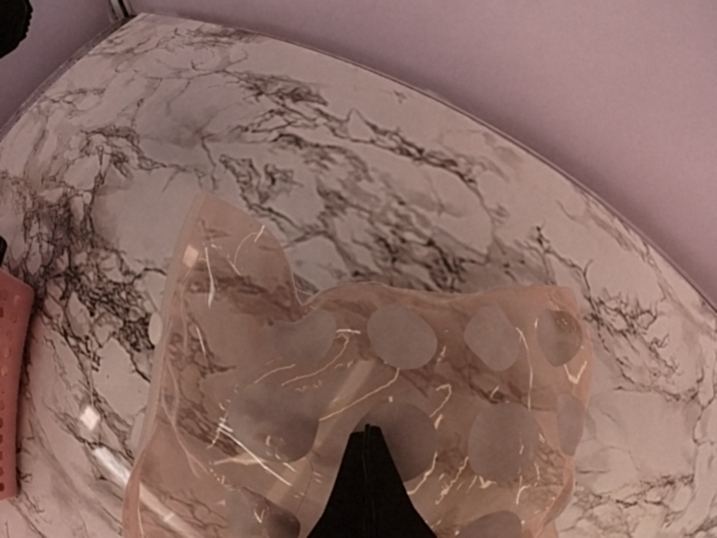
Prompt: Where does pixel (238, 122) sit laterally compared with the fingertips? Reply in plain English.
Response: The horizontal offset in the image from the tool tip to pixel (238, 122) is 9.8cm to the left.

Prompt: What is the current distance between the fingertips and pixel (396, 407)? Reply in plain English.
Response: Measured at the fingertips, my distance to pixel (396, 407) is 2.2cm.

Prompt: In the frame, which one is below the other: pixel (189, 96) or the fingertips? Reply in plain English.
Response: The fingertips appear below pixel (189, 96) in the frame.

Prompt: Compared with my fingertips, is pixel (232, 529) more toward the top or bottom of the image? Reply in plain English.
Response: Pixel (232, 529) is closer to the bottom edge than the fingertips.

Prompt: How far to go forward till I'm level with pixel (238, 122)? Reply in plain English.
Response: Ignoring sideways offset, pixel (238, 122) is ahead of the fingertips along the approach axis by 23.0cm.

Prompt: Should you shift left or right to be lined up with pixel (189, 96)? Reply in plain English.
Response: Aligning the TCP with pixel (189, 96) requires a shift to the left.

